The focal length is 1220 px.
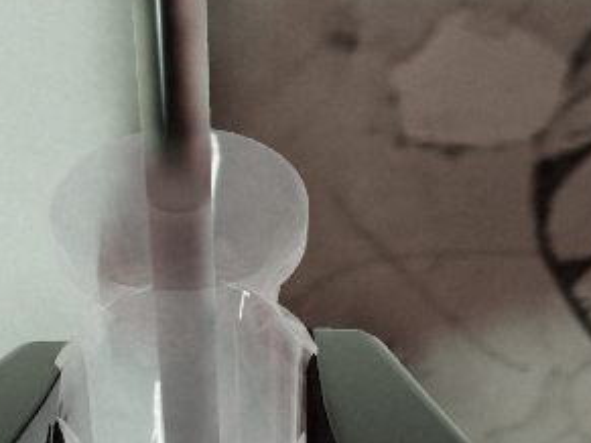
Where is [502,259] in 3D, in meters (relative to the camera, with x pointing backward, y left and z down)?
(-0.097, -0.016, 0.003)

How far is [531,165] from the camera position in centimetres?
9.1

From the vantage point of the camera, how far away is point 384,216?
0.309ft

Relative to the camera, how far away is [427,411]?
0.071 metres

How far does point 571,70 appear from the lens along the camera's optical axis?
8.6 cm

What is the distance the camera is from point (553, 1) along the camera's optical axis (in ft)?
0.271

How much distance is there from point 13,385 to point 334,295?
31 mm

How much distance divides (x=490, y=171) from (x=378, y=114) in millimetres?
10

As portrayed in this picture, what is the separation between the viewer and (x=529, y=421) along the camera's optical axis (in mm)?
109

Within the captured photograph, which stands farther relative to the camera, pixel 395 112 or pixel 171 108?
pixel 395 112

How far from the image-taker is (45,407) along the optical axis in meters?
0.075

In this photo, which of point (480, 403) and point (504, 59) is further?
point (480, 403)

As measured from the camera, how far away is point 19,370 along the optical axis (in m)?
0.081

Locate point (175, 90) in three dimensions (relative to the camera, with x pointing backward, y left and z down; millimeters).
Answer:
(-65, 6, -7)

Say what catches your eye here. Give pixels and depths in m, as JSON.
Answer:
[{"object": "screwdriver", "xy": [169, 419], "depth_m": 0.075}]

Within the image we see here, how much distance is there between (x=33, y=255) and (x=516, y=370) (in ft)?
0.138
